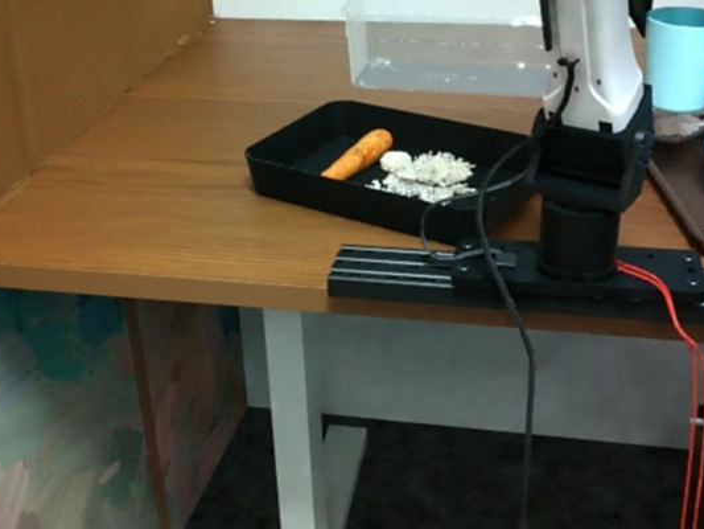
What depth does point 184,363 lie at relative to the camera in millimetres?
1665

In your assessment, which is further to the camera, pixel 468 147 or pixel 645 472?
pixel 645 472

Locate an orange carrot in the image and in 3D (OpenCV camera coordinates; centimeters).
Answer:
[369, 148], at (1.8, -12.1, 110.0)

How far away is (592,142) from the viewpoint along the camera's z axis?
78.9 cm

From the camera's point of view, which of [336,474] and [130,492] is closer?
[130,492]

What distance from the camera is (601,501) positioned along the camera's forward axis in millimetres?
1757

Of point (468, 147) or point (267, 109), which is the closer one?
point (468, 147)

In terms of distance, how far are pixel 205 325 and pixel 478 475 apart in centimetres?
53.8

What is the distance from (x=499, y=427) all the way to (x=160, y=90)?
930 mm

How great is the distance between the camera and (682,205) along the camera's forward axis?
101.2 centimetres

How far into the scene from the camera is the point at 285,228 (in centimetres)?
100.4

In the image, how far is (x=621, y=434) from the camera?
1879mm

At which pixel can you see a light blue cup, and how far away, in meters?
[690, 69], 0.963 meters

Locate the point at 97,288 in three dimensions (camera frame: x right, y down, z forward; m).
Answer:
(-0.231, 0.022, 0.952)

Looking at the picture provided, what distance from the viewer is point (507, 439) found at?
6.249 ft

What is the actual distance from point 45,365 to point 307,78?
49.2cm

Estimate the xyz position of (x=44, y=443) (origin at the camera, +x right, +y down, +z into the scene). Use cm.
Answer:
(-36.4, 21.2, 124.1)

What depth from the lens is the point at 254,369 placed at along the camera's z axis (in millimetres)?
1968

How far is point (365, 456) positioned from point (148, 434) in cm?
46.8
